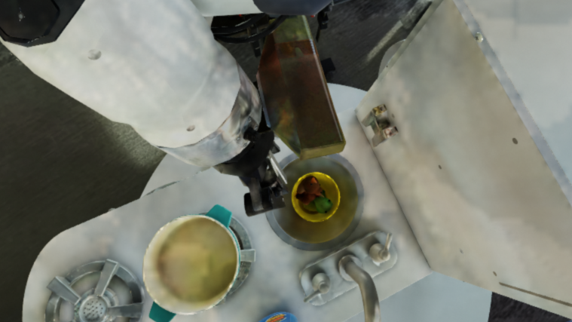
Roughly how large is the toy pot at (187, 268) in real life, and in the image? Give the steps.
Real size ≈ 12.8 cm
Edges: (143, 280), (240, 248)
Size in the image = √((240 - 143)² + (280 - 248)²) = 102 px
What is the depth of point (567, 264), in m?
0.298
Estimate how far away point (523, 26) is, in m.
0.302
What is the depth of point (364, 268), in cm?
58.9
